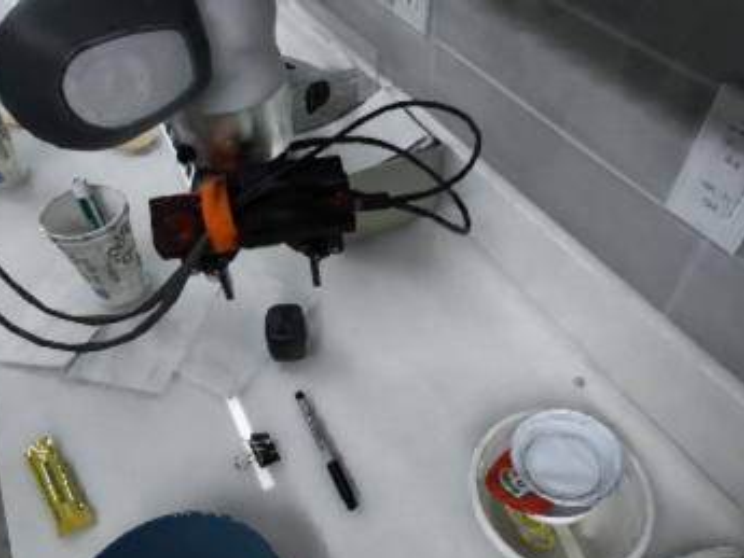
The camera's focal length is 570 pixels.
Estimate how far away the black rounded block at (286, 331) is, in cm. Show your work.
True size ≈ 6.2 cm
Edges: (286, 304), (286, 361)
Size in pixels = 361 - 304 = 57 px
Distance = focal length * true size / size in pixels = 570 * 6.2 / 57 = 62.0 cm
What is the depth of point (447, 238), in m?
0.767
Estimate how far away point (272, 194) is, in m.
0.388
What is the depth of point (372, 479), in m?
0.553
